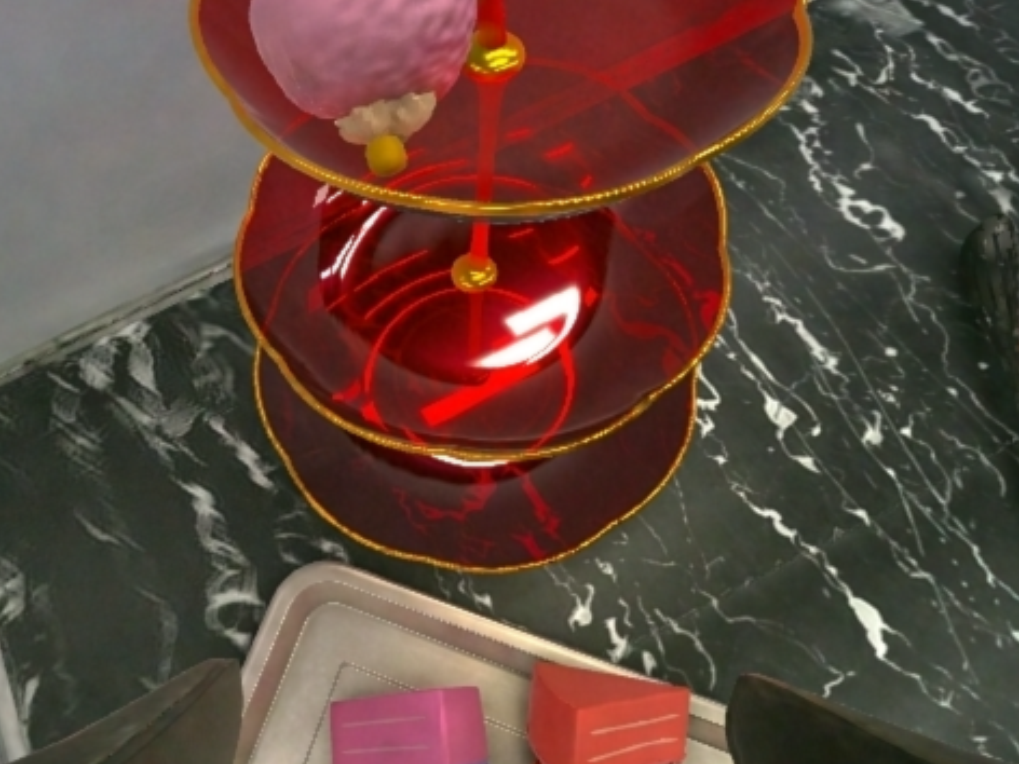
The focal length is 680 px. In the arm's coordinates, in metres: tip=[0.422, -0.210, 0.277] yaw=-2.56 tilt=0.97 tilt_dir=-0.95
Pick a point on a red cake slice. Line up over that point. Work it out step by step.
Red cake slice: pixel (590, 708)
Spot straight below the gripper: (470, 683)
Error right in the picture: about 0.047 m
Error up in the picture: about -0.011 m
Picture right, in the arm's axes = (cos(yaw), sin(yaw)) = (cos(-2.56), sin(-2.56)) = (-0.836, -0.549)
Picture up, in the arm's axes = (-sin(yaw), cos(yaw)) = (0.549, -0.836)
Move = error right * picture right + error up * picture up = 0.047 * (-0.836, -0.549) + (-0.011) * (0.549, -0.836) = (-0.045, -0.017) m
Target = tip + move = (0.422, -0.210) + (-0.045, -0.017) = (0.377, -0.227) m
Length of the move = sqrt((-0.045)^2 + (-0.017)^2) = 0.048 m
Lined up to begin with (within 0.02 m)? 0.048 >= 0.02, so no
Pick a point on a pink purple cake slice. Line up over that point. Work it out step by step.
Pink purple cake slice: pixel (381, 728)
Spot straight below the gripper: (470, 683)
Error right in the picture: about -0.040 m
Error up in the picture: about -0.019 m
Picture right, in the arm's axes = (cos(yaw), sin(yaw)) = (cos(-2.56), sin(-2.56)) = (-0.836, -0.549)
Picture up, in the arm's axes = (-sin(yaw), cos(yaw)) = (0.549, -0.836)
Move = error right * picture right + error up * picture up = -0.040 * (-0.836, -0.549) + (-0.019) * (0.549, -0.836) = (0.023, 0.038) m
Target = tip + move = (0.422, -0.210) + (0.023, 0.038) = (0.445, -0.172) m
Length of the move = sqrt(0.023^2 + 0.038^2) = 0.044 m
Lined up to begin with (within 0.02 m)? 0.044 >= 0.02, so no
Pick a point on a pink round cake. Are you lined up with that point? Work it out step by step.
Pink round cake: pixel (370, 70)
Spot straight below the gripper: (470, 683)
Error right in the picture: about -0.024 m
Error up in the picture: about 0.124 m
Picture right, in the arm's axes = (cos(yaw), sin(yaw)) = (cos(-2.56), sin(-2.56)) = (-0.836, -0.549)
Picture up, in the arm's axes = (-sin(yaw), cos(yaw)) = (0.549, -0.836)
Move = error right * picture right + error up * picture up = -0.024 * (-0.836, -0.549) + 0.124 * (0.549, -0.836) = (0.088, -0.090) m
Target = tip + move = (0.422, -0.210) + (0.088, -0.090) = (0.510, -0.300) m
Length of the move = sqrt(0.088^2 + (-0.090)^2) = 0.126 m
Lined up (within 0.02 m)? 0.126 >= 0.02, so no
